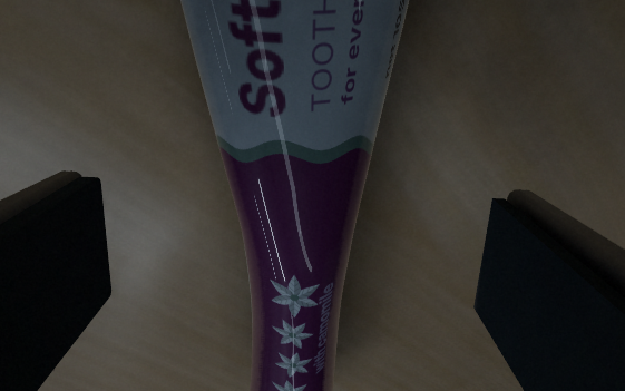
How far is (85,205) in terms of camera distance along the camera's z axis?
69 mm

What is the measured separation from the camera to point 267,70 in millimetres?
71

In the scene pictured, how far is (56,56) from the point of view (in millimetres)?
96

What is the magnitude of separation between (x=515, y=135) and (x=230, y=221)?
0.08m

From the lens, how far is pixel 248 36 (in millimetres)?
69

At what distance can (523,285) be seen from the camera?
0.209 feet

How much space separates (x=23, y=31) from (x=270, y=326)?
0.08 meters

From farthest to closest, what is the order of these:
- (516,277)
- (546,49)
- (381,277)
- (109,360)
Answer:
(109,360) > (381,277) > (546,49) > (516,277)

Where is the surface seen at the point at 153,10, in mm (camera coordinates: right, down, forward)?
(-31, -36, 89)

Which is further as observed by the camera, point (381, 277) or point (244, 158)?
point (381, 277)

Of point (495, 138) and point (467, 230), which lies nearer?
point (495, 138)

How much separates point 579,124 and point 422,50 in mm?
42

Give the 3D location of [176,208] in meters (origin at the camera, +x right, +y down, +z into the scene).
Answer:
(-0.038, 0.004, 0.128)

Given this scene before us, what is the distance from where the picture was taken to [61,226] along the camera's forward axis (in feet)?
0.20

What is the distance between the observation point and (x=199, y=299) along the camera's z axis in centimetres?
15.9

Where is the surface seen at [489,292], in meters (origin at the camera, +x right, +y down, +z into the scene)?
(0.028, 0.015, 0.075)

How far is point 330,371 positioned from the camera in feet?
0.44

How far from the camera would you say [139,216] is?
130 millimetres

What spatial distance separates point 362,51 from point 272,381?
95mm

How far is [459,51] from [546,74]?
0.02 metres

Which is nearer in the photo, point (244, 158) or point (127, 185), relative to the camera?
point (244, 158)

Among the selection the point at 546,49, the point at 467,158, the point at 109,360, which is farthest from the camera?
the point at 109,360

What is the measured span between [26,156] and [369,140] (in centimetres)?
8.8
